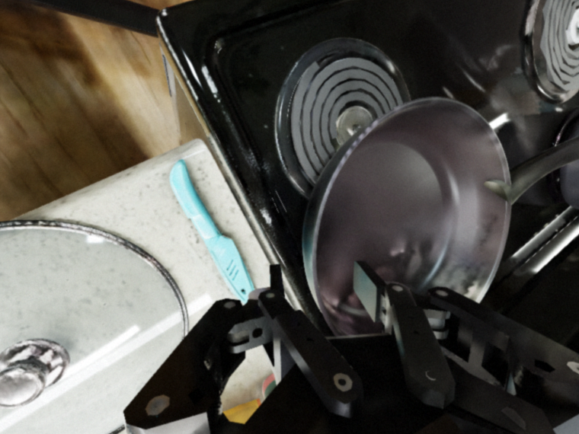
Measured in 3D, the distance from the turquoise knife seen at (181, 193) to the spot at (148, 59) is 38 in.
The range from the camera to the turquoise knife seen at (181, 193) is 10 in.
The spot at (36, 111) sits 33 in from the camera.
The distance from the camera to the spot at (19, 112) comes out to 32 in.
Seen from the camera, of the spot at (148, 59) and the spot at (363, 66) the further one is the spot at (148, 59).
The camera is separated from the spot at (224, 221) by 12 in.
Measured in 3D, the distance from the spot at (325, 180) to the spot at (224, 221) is 6 in.
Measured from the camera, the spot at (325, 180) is 8 in away.
